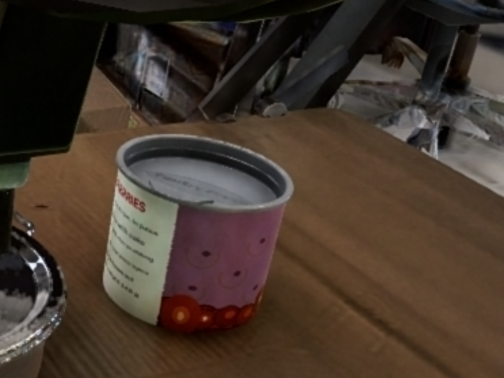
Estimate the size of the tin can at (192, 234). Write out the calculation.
Real size ≈ 6.0 cm
Opposite edges: (112, 214), (272, 254)
Size in the image = √((272 − 112)² + (254 − 214)²) = 165 px
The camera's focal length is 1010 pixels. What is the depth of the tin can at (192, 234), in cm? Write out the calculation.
Depth = focal length × real size / size in the image = 1010 × 6.0 / 165 = 36.7 cm
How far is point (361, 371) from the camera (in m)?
0.364
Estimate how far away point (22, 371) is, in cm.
30.7
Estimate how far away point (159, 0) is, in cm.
10.1
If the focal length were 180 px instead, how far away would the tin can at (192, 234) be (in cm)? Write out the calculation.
Depth = focal length × real size / size in the image = 180 × 6.0 / 165 = 6.5 cm
